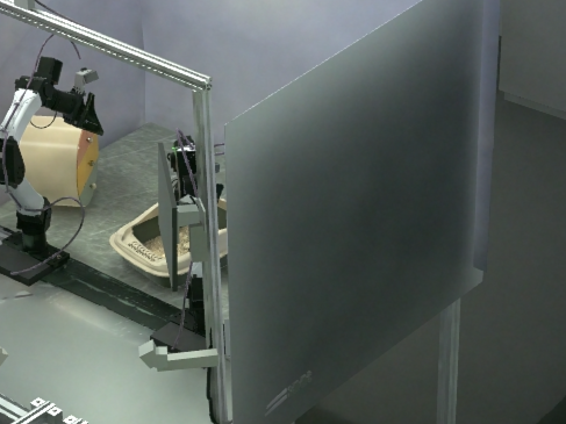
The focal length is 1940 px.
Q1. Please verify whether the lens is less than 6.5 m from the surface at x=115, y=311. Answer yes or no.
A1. Yes

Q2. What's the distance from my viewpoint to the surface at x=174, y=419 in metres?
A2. 4.65 m

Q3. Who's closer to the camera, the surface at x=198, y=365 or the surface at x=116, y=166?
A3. The surface at x=198, y=365

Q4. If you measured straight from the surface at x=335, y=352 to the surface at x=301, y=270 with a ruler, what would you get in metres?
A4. 0.35 m

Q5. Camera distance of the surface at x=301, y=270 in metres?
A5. 4.61 m

